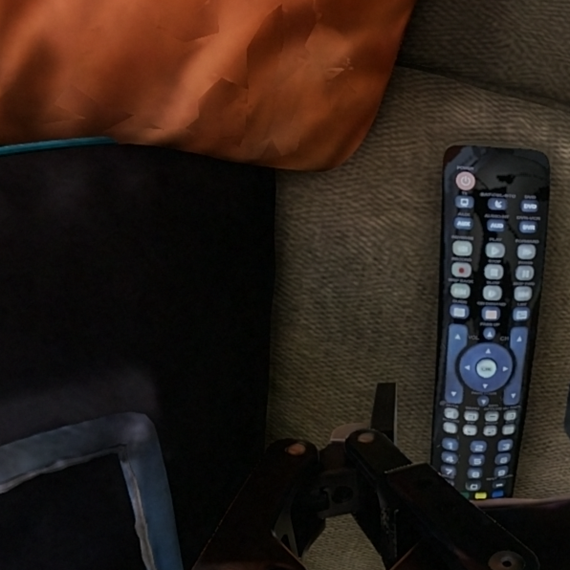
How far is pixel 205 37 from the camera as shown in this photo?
0.145 meters

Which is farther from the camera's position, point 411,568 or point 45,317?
point 45,317

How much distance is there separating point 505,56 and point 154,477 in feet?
0.779

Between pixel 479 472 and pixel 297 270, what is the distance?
14.1cm

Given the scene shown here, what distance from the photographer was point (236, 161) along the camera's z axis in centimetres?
19.3

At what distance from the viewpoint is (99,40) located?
0.439ft

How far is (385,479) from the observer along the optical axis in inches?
3.49

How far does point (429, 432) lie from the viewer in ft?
0.769

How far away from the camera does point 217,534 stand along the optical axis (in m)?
0.082

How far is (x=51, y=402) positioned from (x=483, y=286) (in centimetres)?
17.3

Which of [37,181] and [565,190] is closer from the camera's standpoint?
[37,181]

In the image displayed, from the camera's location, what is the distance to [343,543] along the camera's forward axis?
0.873ft

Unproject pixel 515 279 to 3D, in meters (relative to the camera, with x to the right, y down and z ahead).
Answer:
(0.098, -0.004, 0.176)

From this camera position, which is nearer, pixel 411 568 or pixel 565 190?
pixel 411 568

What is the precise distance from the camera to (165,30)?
0.450ft

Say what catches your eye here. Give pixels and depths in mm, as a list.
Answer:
- black remote [509,264]: 175 mm

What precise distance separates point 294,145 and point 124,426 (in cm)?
12.9

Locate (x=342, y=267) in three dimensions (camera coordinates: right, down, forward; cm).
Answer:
(2.9, -0.9, 22.2)
